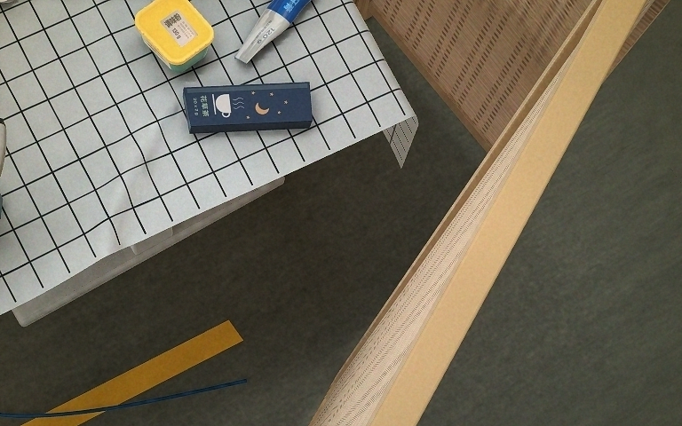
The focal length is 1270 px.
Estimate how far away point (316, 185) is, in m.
2.446
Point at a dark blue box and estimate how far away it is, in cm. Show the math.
Location: (273, 105)
Edge pixels: (185, 110), (311, 104)
Size in the image = √((311 − 185)² + (110 − 104)²) = 126 px
Real size ≈ 16.4 cm
Depth = focal length × real size ÷ size in the image = 1270 × 16.4 ÷ 126 = 165.3 cm
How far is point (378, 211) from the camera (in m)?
2.442
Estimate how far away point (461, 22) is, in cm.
222.5
